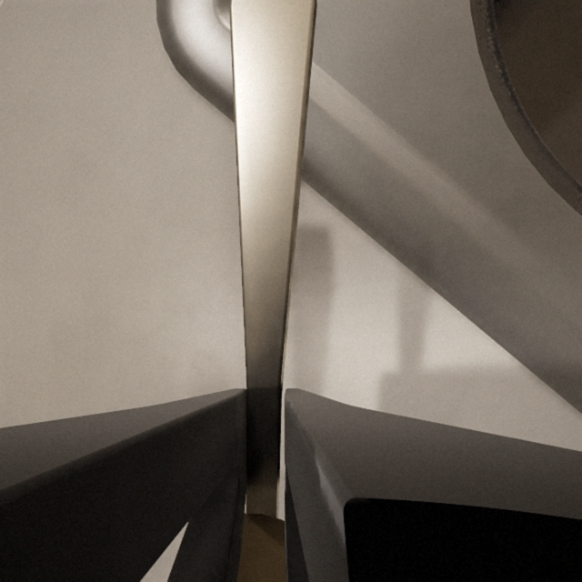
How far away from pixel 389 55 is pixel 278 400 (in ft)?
0.304

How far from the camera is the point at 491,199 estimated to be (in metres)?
0.121

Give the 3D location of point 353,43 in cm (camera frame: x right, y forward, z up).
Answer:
(1.6, 11.8, 6.4)

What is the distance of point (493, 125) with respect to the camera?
0.385ft

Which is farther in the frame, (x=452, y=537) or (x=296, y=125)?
(x=296, y=125)

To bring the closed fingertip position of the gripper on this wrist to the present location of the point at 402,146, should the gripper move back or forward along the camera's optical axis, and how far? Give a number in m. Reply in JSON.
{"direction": "forward", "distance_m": 0.037}

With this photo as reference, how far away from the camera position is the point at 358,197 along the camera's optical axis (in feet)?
0.406

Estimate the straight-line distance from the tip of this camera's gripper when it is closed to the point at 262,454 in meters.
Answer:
0.007

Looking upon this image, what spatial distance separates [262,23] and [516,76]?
259 millimetres

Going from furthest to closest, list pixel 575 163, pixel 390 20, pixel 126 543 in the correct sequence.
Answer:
pixel 575 163 > pixel 390 20 > pixel 126 543

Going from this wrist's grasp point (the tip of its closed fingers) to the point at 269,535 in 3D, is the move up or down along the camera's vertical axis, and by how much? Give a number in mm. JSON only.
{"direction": "down", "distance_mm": 20}

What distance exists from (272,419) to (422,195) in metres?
0.074

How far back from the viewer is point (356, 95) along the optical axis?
0.396ft

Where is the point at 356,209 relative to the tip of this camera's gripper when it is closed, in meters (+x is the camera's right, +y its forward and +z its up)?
(0.022, 0.041, 0.046)

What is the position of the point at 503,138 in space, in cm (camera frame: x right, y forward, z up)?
(5.4, 11.7, 3.9)

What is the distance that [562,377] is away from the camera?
0.126m

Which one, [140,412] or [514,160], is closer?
[140,412]

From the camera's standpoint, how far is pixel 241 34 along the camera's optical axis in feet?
0.221

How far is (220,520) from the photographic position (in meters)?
0.065

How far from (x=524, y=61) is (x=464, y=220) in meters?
0.207

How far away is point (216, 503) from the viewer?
0.222 ft

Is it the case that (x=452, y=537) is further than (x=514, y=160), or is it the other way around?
(x=514, y=160)

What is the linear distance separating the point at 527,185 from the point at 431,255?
3.0 centimetres

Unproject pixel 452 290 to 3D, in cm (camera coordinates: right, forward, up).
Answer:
(4.4, 12.6, 0.0)

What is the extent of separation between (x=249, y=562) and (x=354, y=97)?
4.37 inches

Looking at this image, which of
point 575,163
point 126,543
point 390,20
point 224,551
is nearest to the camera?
point 126,543

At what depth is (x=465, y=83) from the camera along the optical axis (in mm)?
116
